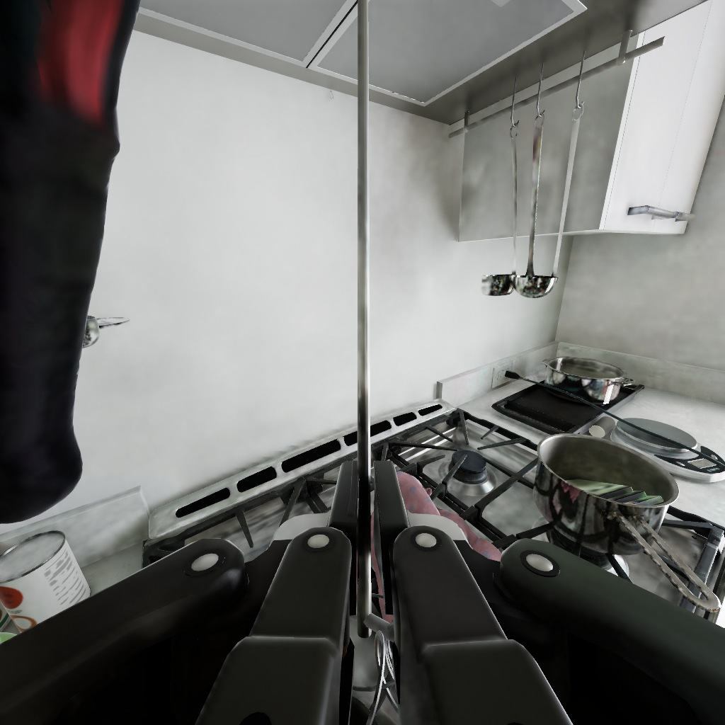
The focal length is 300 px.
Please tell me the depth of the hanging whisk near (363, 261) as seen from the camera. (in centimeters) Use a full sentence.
The camera sees the hanging whisk near (363, 261) at a depth of 9.6 centimeters.
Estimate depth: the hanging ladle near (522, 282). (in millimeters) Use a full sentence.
From the lens, the hanging ladle near (522, 282) is about 576 millimeters away.
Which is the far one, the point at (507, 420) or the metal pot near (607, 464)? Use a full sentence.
Of the point at (507, 420) and the metal pot near (607, 464), the camera is farther from the point at (507, 420).
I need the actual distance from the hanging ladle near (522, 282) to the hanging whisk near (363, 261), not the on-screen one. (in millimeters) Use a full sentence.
The actual distance between the hanging ladle near (522, 282) and the hanging whisk near (363, 261) is close to 584 millimeters.
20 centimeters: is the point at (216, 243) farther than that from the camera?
Yes
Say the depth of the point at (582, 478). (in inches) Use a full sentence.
Relative to the camera, the point at (582, 478) sits at a depth of 21.9 inches.
